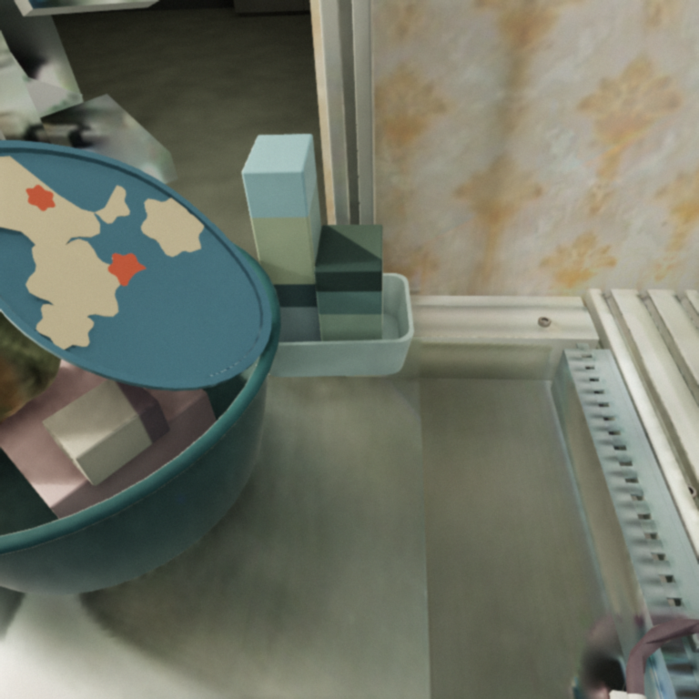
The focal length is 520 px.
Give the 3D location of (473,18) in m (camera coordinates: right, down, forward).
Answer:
(0.077, -0.205, 0.325)

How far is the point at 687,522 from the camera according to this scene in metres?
0.30

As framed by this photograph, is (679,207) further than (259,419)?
Yes

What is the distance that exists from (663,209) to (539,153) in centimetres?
10.9

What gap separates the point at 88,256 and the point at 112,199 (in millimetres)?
34

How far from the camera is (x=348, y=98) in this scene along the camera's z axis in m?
0.34

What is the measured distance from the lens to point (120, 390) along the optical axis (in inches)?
11.24

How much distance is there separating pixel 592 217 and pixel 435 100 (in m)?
0.15

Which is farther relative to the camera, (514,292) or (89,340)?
(514,292)

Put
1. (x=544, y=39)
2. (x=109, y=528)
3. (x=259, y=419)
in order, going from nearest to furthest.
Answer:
(x=109, y=528) → (x=259, y=419) → (x=544, y=39)

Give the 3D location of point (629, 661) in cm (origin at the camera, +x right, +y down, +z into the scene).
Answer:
(12.3, 13.7, 23.0)

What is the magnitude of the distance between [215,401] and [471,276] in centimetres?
23.8

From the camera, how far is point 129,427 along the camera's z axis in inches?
10.73

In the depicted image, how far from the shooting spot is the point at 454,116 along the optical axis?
0.36m

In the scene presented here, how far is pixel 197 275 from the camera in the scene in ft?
0.89

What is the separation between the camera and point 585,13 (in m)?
0.32

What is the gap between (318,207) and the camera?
13.85 inches
